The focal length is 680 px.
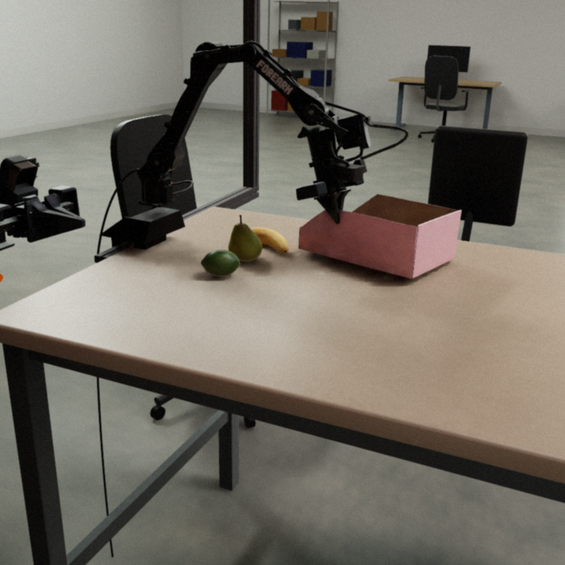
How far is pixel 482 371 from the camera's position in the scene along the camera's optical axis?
1.09 m

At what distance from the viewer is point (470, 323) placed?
1.26m

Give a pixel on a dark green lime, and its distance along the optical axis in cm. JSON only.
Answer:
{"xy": [217, 261], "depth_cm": 143.3}

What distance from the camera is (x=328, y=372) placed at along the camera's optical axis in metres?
1.07

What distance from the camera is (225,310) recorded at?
4.243 ft

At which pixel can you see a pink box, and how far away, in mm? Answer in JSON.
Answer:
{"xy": [374, 245], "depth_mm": 1475}

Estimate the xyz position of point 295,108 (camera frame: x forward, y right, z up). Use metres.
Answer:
(1.454, 0.029, 0.371)

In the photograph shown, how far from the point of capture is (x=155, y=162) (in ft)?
5.10

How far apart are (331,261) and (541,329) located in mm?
510

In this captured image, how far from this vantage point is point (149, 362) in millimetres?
1097

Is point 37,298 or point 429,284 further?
point 429,284

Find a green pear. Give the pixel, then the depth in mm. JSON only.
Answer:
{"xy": [246, 252], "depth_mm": 1533}

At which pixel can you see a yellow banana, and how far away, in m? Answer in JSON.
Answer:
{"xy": [274, 238], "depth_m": 1.631}

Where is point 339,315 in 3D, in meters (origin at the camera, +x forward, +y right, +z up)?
(1.283, 0.107, -0.063)

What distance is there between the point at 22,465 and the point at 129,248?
54.2 cm

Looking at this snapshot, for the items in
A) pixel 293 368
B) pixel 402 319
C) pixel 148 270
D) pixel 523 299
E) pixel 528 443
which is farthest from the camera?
pixel 148 270

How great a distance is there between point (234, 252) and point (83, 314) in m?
0.40

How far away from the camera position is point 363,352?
1140 millimetres

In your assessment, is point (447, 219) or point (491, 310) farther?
point (447, 219)

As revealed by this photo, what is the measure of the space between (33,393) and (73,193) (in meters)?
0.45

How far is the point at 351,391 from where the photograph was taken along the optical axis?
3.343ft
